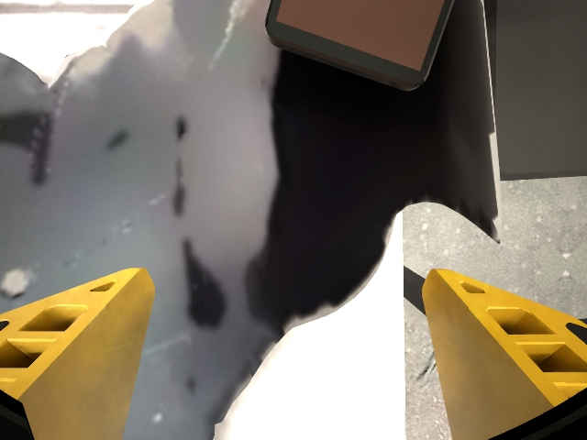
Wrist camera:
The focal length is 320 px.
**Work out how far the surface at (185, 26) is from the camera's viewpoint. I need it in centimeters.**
approx. 20.5cm

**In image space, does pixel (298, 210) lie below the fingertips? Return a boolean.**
false

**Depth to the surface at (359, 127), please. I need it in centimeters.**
approx. 22.0cm

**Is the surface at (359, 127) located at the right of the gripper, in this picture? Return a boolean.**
true

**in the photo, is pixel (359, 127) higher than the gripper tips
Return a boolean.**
true

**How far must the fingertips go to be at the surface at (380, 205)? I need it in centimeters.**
approx. 13.8cm

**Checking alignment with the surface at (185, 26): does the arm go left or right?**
left

